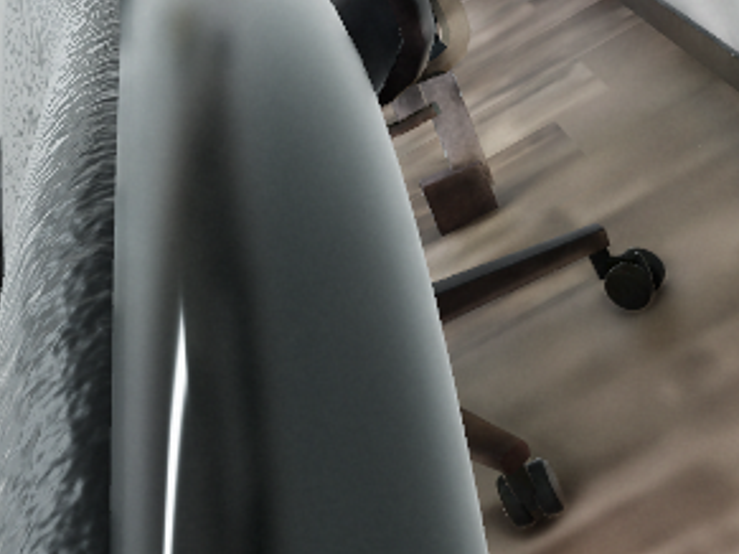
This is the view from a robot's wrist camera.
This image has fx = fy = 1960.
Is it pixel (321, 311) or pixel (633, 252) that's closer to the camera?
=> Pixel (321, 311).
Estimate how far from the lens pixel (425, 331) is.
=> 112 millimetres.
Can you tell how far pixel (267, 359) is from the camera?
=> 103 millimetres.
I'd like the distance from the camera to pixel (331, 504).
=> 96 millimetres.
Estimate how far pixel (267, 359) lies from pixel (331, 504) in the physical scene.
=> 11 millimetres.
Distance of pixel (250, 306) from the lens?
=> 107 millimetres.
If I'm looking through this camera, how far away is pixel (295, 494)?
=> 96 millimetres.
